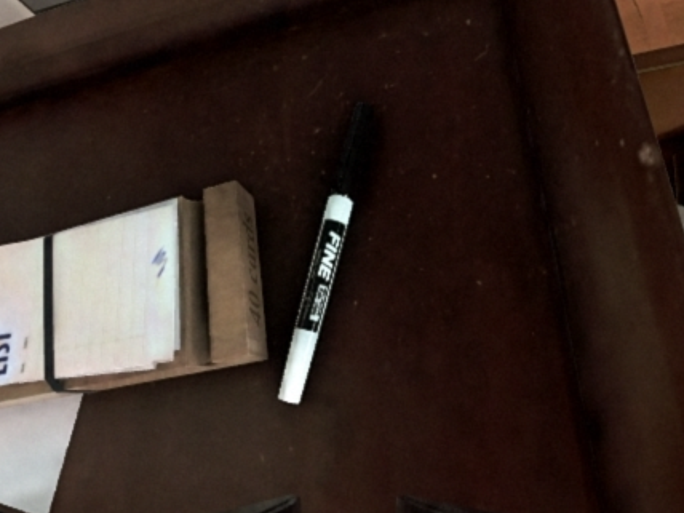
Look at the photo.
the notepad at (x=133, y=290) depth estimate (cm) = 18.1
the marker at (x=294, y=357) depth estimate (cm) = 16.6
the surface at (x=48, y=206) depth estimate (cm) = 24.6
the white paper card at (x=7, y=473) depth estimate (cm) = 19.3
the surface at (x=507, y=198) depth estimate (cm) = 17.4
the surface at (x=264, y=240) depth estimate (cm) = 19.9
